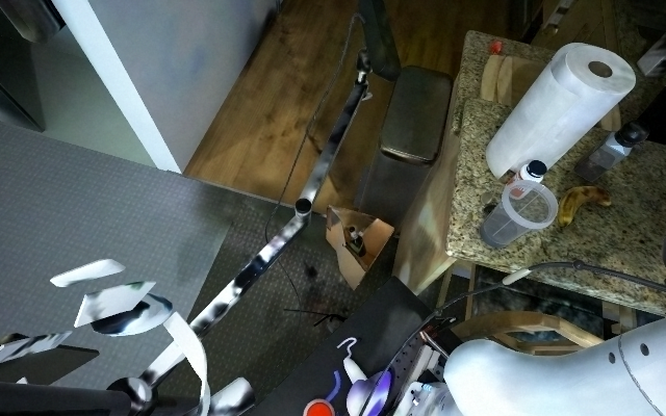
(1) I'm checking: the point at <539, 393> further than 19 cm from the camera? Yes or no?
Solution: yes
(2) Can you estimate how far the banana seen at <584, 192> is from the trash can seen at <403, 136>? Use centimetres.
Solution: Just about 61.3 cm.
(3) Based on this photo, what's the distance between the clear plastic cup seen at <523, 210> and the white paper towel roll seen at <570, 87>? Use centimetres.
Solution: Around 25.5 cm.
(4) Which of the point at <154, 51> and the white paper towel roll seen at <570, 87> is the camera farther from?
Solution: the point at <154, 51>
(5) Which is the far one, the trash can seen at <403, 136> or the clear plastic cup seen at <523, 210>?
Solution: The trash can is further.
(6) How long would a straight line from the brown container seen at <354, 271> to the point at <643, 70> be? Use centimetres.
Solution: Best guess: 130.2 cm.
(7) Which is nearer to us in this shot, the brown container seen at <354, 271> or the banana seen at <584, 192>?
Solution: The banana sits closer.
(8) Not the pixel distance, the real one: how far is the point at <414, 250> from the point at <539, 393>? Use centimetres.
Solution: Somewhere around 92.9 cm.
